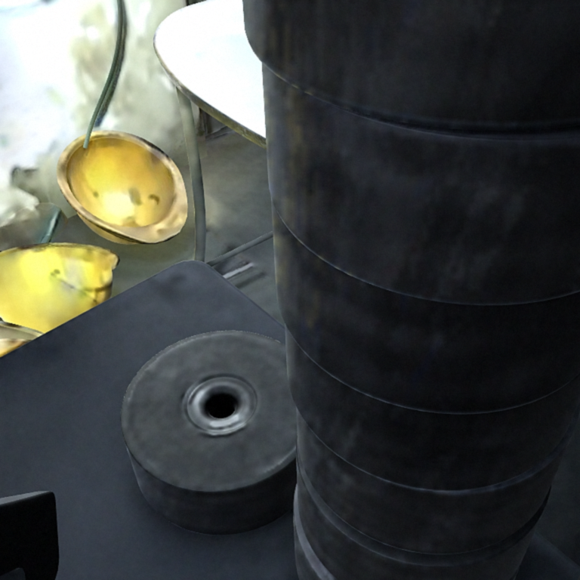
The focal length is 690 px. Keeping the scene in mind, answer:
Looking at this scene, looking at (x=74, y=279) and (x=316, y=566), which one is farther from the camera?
(x=74, y=279)

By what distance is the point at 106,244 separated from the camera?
138.0cm

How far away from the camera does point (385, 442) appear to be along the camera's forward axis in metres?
0.197

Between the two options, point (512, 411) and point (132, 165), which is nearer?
point (512, 411)

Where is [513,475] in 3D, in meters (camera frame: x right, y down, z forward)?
(0.067, 0.055, 0.207)

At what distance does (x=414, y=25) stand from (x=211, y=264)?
103.1 cm

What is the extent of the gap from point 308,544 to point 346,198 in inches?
7.37

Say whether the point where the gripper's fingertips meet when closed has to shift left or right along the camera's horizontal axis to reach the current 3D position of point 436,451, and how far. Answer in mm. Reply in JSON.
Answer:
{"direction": "right", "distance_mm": 31}

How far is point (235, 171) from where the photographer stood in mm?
1560

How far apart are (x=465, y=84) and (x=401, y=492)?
13.8cm

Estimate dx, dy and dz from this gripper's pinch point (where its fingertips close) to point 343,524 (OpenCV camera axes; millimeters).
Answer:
(9, 42, 125)

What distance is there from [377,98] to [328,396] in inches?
4.05

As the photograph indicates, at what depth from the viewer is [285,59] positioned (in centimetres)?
13.0

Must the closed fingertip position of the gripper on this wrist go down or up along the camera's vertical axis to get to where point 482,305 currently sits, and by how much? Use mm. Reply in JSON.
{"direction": "up", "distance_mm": 38}

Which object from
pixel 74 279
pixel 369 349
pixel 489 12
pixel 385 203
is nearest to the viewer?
pixel 489 12

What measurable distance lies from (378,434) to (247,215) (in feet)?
4.139

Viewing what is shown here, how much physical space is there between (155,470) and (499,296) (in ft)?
0.693

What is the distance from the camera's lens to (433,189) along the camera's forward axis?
0.421 feet

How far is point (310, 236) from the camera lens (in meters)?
0.157

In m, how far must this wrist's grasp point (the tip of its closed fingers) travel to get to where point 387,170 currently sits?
0.065

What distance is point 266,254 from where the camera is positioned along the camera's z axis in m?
1.343

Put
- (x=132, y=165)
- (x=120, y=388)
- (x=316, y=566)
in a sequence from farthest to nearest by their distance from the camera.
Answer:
(x=132, y=165)
(x=120, y=388)
(x=316, y=566)

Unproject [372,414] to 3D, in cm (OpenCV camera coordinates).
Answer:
(2.3, 3.4, 19.1)

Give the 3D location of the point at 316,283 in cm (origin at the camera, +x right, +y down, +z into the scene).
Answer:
(0.6, -0.2, 16.8)

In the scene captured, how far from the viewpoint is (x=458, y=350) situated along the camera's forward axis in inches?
6.26

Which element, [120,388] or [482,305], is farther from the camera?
[120,388]

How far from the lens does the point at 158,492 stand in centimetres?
31.7
